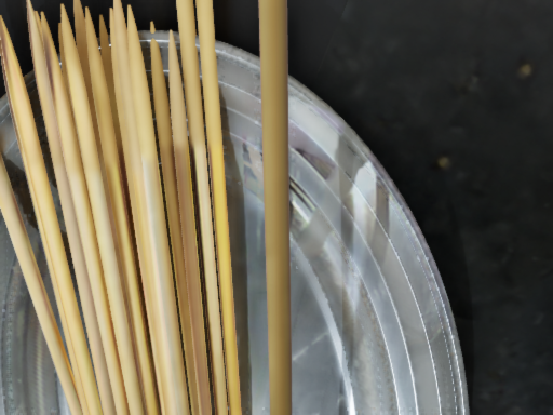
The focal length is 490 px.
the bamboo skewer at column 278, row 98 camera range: 7.4 cm.
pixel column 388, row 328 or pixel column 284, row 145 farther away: Pixel column 388, row 328.
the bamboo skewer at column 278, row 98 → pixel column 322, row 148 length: 7.7 cm.
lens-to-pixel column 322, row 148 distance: 15.0 cm.
